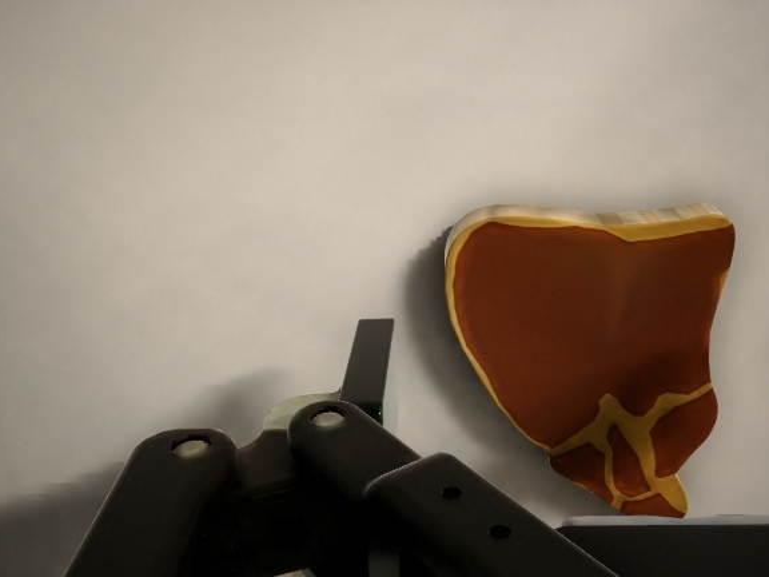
To line the gripper up with the brown toy steak at 610,310, it should move 8 mm to the right and 3 mm up.
From the hand's current position, pixel 134,318 is to the left.
Pixel 665,449 sits 43 mm from the gripper's fingertips.
